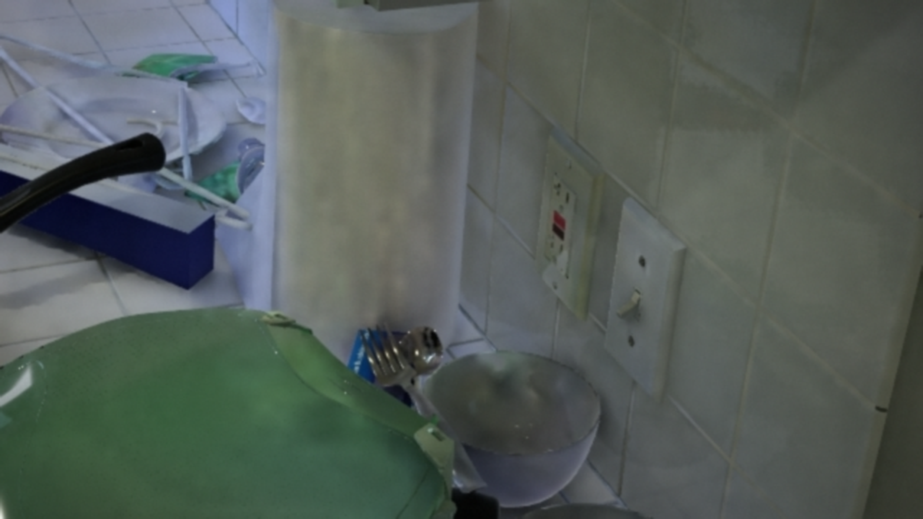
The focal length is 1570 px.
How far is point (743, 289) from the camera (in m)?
0.903
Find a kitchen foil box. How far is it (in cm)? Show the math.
Position in the image: (94, 224)
Opposite edges: (111, 256), (138, 187)
Size in the image = sqrt((138 - 111)**2 + (256 - 187)**2) = 74 px
True size ~ 6.2 cm
Depth = focal length * true size / size in the image = 1570 * 6.2 / 74 = 131.5 cm
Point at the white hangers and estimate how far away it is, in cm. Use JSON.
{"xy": [166, 172], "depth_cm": 140.3}
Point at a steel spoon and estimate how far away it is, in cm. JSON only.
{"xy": [413, 348], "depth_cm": 113.0}
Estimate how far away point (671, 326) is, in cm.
98.0
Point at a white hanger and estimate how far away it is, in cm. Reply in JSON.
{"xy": [136, 72], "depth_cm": 162.5}
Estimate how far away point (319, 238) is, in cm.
115.2
